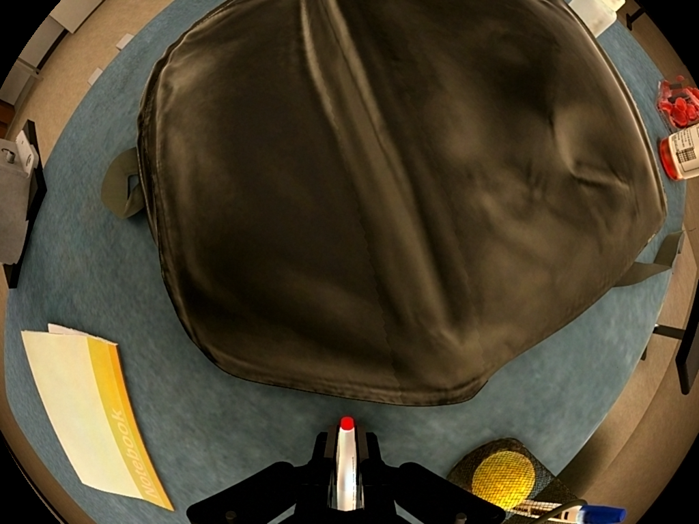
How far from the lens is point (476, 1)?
86 mm

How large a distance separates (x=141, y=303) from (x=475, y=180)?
0.232 meters

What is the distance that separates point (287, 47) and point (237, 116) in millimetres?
53

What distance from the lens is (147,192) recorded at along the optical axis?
0.139 metres

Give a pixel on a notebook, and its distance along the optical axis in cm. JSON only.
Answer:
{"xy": [69, 370], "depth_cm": 14.5}

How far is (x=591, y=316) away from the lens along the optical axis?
0.164 meters

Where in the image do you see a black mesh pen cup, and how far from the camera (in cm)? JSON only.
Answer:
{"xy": [463, 467], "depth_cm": 16.1}

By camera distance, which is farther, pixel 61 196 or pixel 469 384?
pixel 61 196

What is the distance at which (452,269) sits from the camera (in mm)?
105

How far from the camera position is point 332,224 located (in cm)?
12.6

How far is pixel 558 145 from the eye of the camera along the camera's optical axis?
9.4 centimetres

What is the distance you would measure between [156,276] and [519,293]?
23.0 cm

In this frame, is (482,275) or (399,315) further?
(399,315)

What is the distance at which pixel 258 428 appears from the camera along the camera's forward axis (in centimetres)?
16.4

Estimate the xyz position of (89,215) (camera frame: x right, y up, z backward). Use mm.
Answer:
(-242, 43, -163)

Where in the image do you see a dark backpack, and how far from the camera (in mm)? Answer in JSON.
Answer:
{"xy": [353, 166], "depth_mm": 120}

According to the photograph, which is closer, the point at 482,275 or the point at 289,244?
the point at 482,275

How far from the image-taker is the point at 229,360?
0.452ft

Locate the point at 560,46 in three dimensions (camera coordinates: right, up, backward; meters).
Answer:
(0.127, 0.130, -0.087)

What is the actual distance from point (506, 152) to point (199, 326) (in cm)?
18.3
